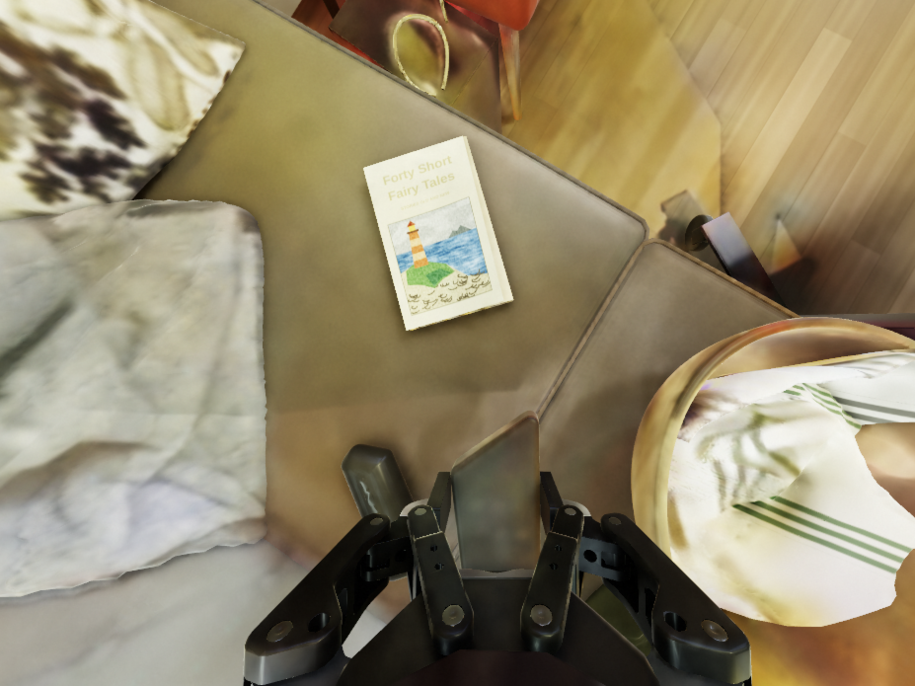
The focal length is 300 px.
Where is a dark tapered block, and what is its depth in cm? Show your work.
Position in the image: (495, 521)
Opposite edges: (452, 490), (539, 489)
Size in pixels = sqrt((539 - 452)**2 + (490 - 489)**2) = 87 px
Real size ~ 5.1 cm
Depth = focal length * real size / size in pixels = 300 * 5.1 / 87 = 17.6 cm
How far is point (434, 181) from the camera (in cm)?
33.8
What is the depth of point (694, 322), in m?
0.341
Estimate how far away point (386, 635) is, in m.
0.085
